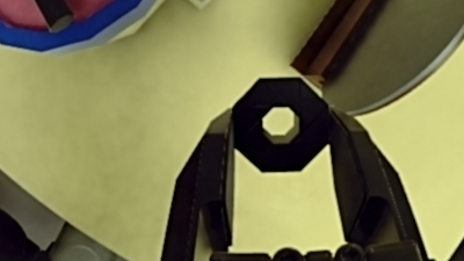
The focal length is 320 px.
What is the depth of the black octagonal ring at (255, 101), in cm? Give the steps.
Real size ≈ 3.4 cm
Edge pixels: (280, 76), (280, 172)
Apparent size = 172 - 76 = 96 px
Depth = focal length · real size / apparent size = 320 · 3.4 / 96 = 11.3 cm
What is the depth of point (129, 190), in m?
0.247
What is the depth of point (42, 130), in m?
0.228
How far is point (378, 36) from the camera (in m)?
0.193
